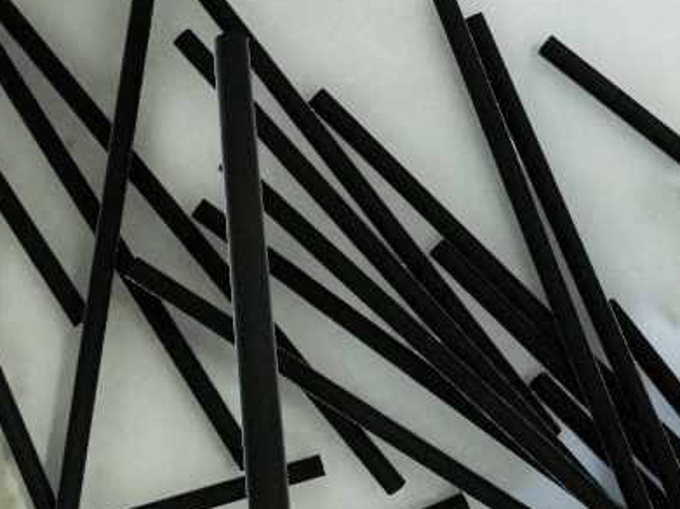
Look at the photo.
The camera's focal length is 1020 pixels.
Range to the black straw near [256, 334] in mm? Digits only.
105

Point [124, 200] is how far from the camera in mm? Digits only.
181

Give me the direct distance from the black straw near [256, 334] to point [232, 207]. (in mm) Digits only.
15

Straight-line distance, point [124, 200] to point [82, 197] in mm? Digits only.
8

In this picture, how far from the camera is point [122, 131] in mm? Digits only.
180

